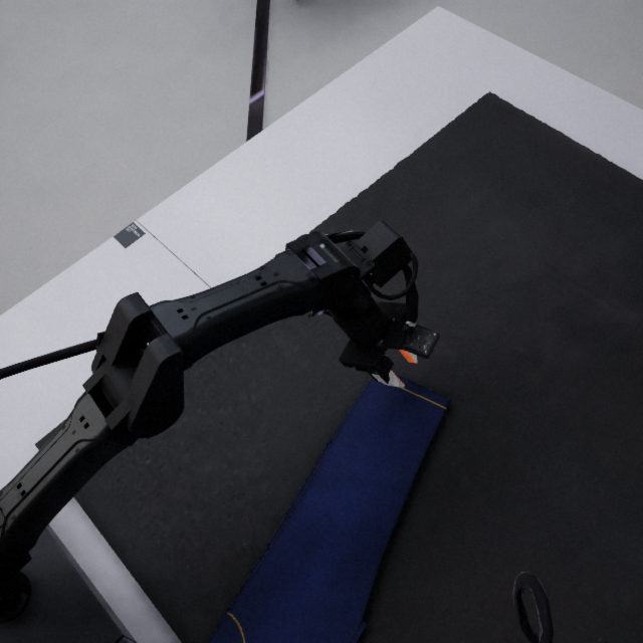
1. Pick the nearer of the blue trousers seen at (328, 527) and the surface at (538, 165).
the blue trousers seen at (328, 527)
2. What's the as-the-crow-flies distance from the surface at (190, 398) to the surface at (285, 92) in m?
1.71 m
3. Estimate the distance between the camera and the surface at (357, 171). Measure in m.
1.28 m
